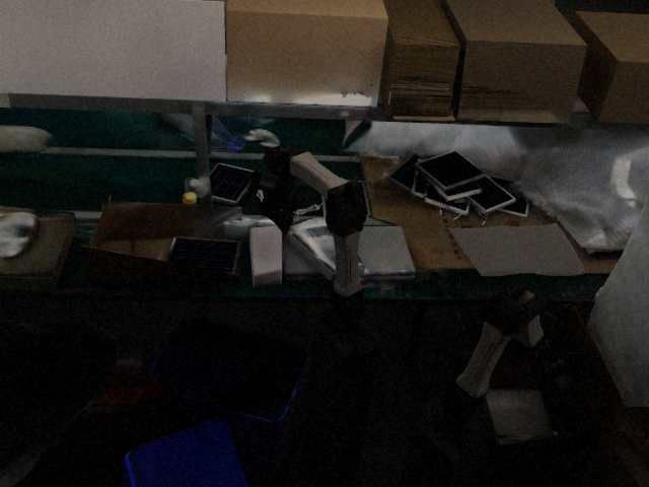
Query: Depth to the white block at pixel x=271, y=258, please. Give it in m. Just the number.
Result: 2.17
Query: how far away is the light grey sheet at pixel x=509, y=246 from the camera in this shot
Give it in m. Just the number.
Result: 2.39
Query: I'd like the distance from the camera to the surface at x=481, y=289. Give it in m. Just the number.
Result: 2.23
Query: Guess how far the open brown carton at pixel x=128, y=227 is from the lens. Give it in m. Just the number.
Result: 2.28
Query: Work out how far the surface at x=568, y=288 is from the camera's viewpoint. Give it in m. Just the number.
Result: 2.27
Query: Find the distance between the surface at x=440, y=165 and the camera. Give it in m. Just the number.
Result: 2.59
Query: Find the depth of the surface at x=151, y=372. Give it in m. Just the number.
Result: 2.34
